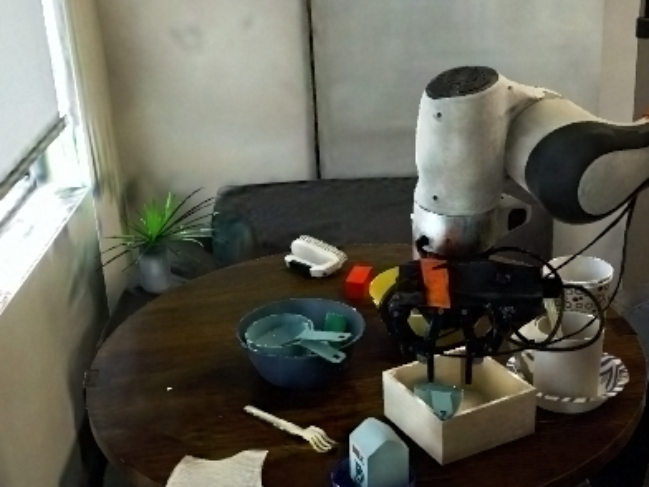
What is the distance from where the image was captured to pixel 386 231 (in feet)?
9.655

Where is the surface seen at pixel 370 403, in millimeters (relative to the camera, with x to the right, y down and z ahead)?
(58, 205, 1384)

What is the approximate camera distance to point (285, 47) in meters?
3.055

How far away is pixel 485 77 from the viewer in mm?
1046

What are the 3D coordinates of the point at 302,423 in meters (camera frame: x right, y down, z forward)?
(-0.028, 0.225, 1.348)

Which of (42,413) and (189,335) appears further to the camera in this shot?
(42,413)

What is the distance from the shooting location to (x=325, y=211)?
293.7cm

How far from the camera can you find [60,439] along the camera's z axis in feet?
8.250

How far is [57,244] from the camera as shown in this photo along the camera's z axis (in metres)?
2.552

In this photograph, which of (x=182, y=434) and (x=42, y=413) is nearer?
(x=182, y=434)

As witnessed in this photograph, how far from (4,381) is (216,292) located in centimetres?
67.6

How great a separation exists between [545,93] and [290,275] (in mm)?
752

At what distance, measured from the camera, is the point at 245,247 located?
296.4cm

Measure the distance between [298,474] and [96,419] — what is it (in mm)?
301

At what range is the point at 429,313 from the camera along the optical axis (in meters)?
1.172

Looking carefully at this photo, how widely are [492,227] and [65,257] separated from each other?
67.43 inches

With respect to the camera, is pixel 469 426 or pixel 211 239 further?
pixel 211 239
